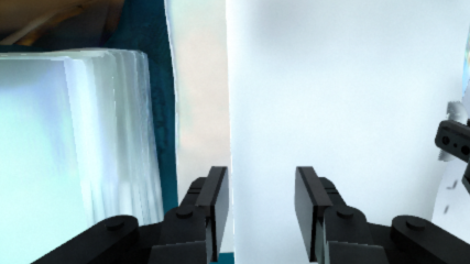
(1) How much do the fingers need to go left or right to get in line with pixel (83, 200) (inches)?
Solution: left by 5in
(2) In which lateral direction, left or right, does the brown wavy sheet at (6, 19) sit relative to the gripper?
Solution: left
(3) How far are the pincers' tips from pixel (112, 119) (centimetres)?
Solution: ~16cm
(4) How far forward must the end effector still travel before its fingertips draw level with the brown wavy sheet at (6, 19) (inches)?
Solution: ~8in
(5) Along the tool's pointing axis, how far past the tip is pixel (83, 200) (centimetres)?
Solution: ~7cm
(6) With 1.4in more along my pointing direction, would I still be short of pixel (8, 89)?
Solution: yes
